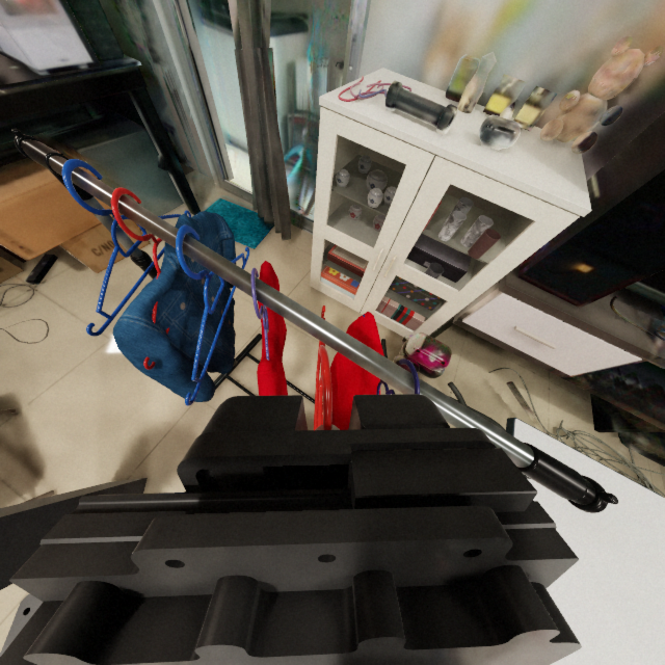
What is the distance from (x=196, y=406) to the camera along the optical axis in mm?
1019

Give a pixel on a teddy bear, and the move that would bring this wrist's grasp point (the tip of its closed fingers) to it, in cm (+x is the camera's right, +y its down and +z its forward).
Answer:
(574, 109), offset (77.5, -78.4, 50.5)

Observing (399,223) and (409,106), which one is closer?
(409,106)

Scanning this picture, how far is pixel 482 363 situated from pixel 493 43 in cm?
142.9

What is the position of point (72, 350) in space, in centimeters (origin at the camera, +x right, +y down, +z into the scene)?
(-133.3, 9.3, 105.4)

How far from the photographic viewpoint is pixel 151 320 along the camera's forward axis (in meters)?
0.325

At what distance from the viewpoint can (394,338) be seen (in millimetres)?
1351

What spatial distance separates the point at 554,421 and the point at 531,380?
24.7cm

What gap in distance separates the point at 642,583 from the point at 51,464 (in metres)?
1.749

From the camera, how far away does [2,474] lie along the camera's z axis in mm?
820

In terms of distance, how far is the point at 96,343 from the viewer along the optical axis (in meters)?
1.086

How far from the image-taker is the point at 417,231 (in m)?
0.786

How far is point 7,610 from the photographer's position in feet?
2.230

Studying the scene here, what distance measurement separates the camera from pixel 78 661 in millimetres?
25

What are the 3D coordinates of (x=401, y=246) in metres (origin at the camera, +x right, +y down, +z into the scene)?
(0.290, -0.360, 0.865)

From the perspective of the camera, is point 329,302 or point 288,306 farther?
point 329,302

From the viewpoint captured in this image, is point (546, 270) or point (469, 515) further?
point (546, 270)

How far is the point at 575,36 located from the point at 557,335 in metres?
0.946
